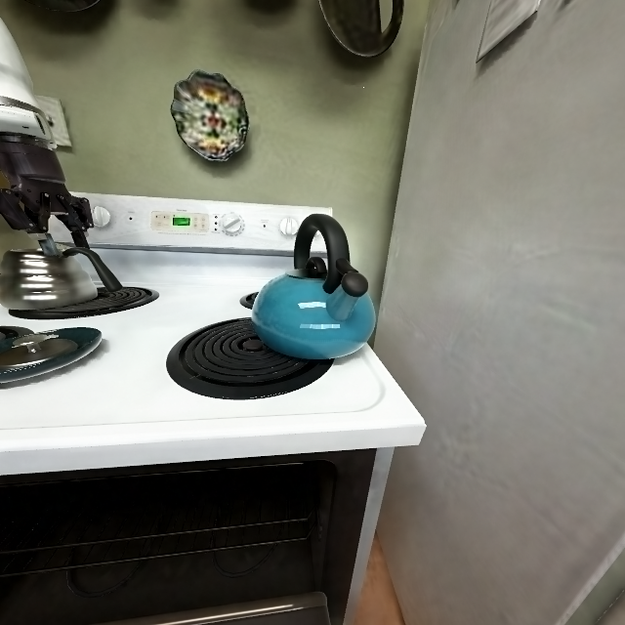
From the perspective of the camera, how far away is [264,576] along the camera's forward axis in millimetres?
515

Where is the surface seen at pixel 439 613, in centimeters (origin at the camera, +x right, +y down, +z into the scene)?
(28.9, 68.2, 52.0)

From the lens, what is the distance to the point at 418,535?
0.603 metres

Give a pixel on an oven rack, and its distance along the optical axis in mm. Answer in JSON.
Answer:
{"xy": [53, 568], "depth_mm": 362}

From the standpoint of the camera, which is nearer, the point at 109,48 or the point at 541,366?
the point at 541,366

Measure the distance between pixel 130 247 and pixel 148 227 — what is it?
0.312 ft

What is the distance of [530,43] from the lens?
0.343m

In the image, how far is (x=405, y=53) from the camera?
27.66 inches

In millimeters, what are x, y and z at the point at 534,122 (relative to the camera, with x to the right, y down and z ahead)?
(325, -278, 336)

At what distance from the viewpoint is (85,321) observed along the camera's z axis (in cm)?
41.5

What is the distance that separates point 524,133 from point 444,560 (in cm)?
83.5

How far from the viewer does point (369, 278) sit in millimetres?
931

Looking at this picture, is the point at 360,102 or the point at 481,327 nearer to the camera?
the point at 481,327

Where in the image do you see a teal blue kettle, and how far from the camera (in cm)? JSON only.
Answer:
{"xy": [317, 321], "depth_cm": 28.1}

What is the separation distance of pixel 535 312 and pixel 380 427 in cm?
30.0

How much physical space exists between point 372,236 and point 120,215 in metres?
0.790

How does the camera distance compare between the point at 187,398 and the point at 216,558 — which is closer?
the point at 187,398

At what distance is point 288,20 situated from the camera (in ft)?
2.118

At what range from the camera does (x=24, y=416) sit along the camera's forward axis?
0.212 m
